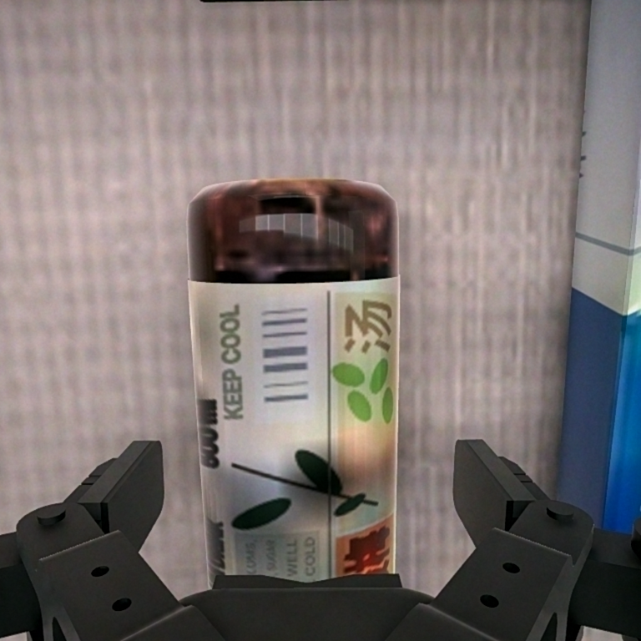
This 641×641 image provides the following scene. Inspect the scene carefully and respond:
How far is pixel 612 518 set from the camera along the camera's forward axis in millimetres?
160

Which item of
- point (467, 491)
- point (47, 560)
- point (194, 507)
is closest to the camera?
point (47, 560)

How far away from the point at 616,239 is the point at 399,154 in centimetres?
7.8

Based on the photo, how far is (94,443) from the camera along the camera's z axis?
189mm

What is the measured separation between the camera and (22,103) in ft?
0.560

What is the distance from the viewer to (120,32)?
168 mm

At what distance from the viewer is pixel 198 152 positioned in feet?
0.574

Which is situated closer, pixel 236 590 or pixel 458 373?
pixel 236 590

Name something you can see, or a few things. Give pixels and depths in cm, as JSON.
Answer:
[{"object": "dark brown bottle", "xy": [296, 339], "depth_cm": 12.1}]

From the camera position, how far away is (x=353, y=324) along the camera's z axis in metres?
0.125

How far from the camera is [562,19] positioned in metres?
0.173

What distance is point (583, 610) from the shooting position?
93 mm

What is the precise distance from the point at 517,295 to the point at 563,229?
30mm

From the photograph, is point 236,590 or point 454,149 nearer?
point 236,590

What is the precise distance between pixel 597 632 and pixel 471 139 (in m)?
0.212

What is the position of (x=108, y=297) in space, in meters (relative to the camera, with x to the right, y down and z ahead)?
(-0.079, -0.009, 0.181)

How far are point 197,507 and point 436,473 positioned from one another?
0.097 m

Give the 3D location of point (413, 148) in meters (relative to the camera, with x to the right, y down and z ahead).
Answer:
(0.034, -0.063, 0.177)
